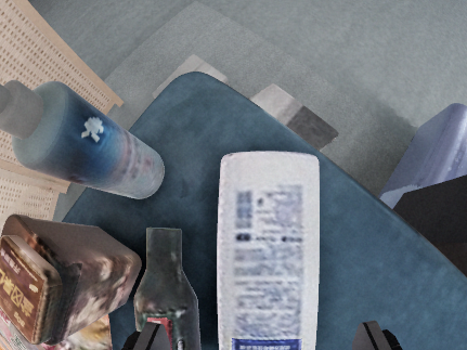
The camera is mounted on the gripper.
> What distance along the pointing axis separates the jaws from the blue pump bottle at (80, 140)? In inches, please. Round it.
1 in
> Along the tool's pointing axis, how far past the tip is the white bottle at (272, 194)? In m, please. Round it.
0.09 m
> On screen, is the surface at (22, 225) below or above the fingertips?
above
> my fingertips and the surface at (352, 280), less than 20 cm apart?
yep
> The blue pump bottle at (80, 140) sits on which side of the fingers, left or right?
left
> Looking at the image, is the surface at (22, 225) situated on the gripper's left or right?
left
